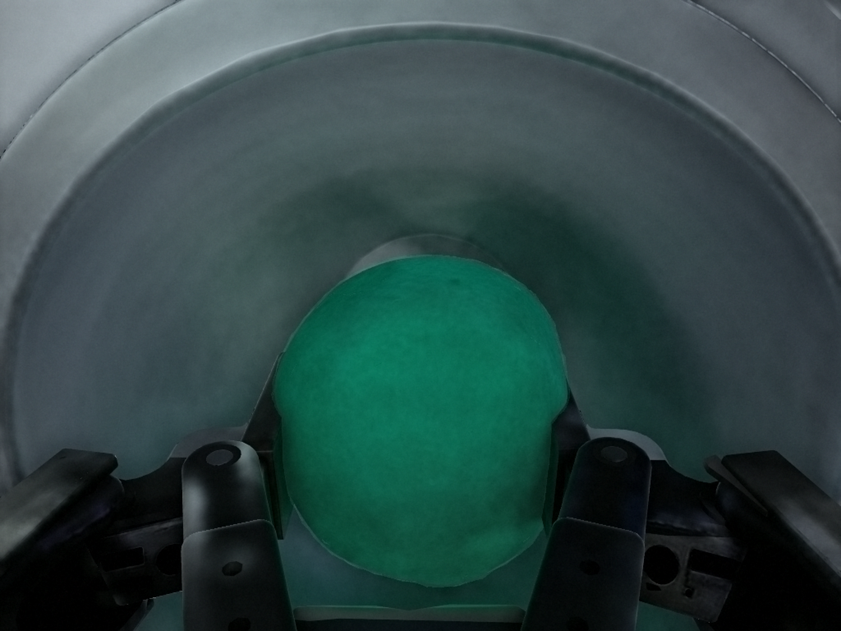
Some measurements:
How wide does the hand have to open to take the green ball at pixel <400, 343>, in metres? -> 0.051 metres
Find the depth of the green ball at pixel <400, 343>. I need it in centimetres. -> 11.9 centimetres
